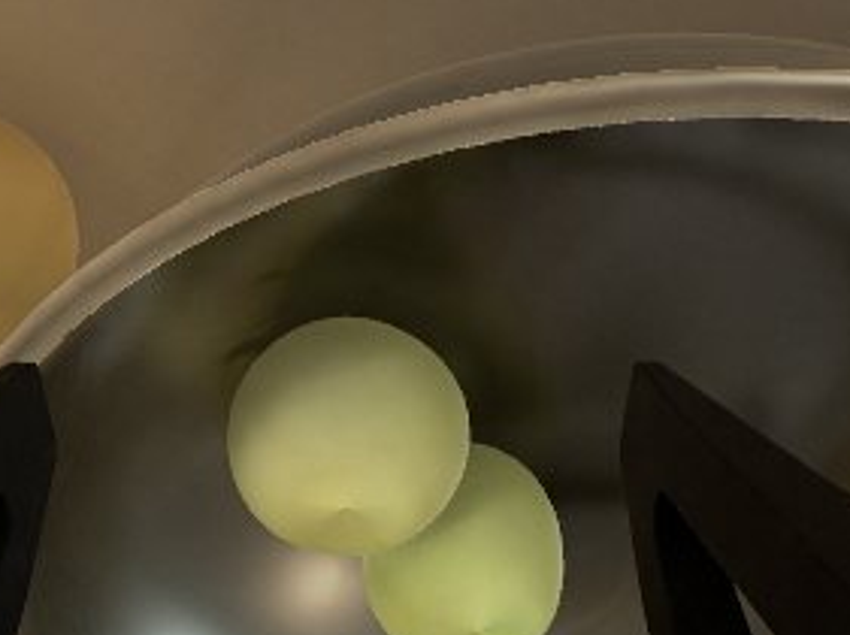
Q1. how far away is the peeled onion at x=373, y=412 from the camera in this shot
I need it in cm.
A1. 21.0

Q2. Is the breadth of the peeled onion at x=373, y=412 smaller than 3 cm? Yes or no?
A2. No

